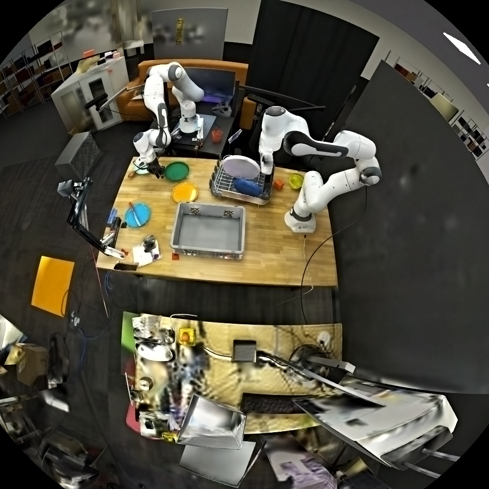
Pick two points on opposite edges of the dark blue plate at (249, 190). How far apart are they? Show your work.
Real size ≈ 17.8 cm
Opposite edges: (233, 183), (261, 192)
Size in pixels = √((261 - 233)² + (192 - 183)²) = 29 px
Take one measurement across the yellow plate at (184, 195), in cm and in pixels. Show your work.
Real size ≈ 17.7 cm
Opposite edges: (171, 193), (198, 191)
Size in pixels = √((198 - 171)² + (193 - 191)²) = 27 px
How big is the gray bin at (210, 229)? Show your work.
Real size ≈ 39.9 cm
Opposite edges: (172, 226), (244, 233)
Size in pixels = √((244 - 172)² + (233 - 226)²) = 72 px
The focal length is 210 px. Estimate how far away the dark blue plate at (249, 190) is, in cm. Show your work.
Distance from the camera = focal length · real size / size in pixels = 210 · 17.8 / 29 = 128.9 cm
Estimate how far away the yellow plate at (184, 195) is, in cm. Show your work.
Distance from the camera = focal length · real size / size in pixels = 210 · 17.7 / 27 = 137.7 cm
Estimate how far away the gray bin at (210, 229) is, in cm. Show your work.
Distance from the camera = focal length · real size / size in pixels = 210 · 39.9 / 72 = 116.4 cm
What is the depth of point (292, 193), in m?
1.45
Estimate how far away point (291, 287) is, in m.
1.80
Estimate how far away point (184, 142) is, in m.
1.44
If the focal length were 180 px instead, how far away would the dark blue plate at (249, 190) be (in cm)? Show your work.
Distance from the camera = focal length · real size / size in pixels = 180 · 17.8 / 29 = 110.5 cm
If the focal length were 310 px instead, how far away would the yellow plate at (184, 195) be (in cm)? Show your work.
Distance from the camera = focal length · real size / size in pixels = 310 · 17.7 / 27 = 203.2 cm
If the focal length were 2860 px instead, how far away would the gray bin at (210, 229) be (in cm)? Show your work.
Distance from the camera = focal length · real size / size in pixels = 2860 · 39.9 / 72 = 1584.9 cm
